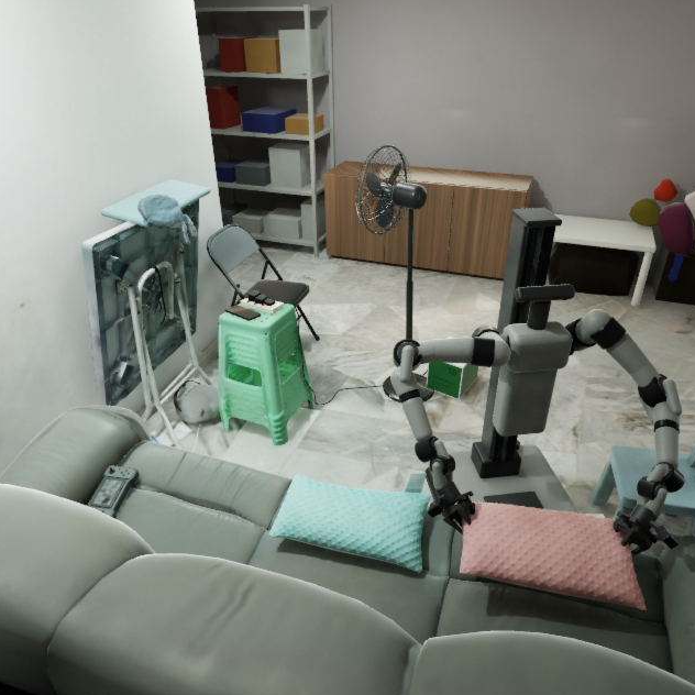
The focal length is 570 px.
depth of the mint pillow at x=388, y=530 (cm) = 161
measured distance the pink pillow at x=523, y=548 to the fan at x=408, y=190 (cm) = 162
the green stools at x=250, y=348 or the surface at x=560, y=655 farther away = green stools at x=250, y=348
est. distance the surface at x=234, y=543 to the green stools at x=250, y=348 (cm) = 104
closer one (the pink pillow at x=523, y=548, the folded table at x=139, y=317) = pink pillow
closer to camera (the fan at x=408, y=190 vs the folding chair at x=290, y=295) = fan
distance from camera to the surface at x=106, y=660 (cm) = 87
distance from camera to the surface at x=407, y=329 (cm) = 291
